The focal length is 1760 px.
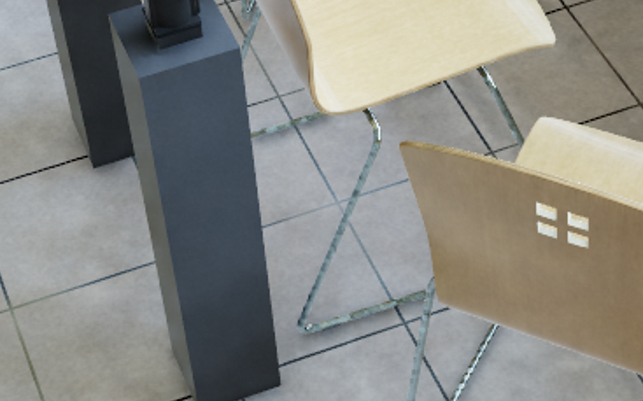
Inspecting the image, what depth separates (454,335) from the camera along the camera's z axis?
2888 millimetres

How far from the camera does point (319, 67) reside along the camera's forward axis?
8.889 feet

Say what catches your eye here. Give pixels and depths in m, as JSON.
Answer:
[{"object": "wooden chair", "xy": [440, 13], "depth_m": 2.750}]

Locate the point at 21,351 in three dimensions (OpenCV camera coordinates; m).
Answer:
(-0.499, 0.251, 2.916)

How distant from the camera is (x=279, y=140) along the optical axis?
3.221 metres

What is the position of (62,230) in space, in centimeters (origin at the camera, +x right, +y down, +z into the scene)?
(-45.9, 5.3, 309.9)

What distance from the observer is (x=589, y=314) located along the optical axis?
2.173 meters

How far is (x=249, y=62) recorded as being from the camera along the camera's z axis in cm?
337.3

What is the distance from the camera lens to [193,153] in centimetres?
240.3

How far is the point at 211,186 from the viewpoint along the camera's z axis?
2.460 m

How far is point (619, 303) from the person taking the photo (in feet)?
6.966
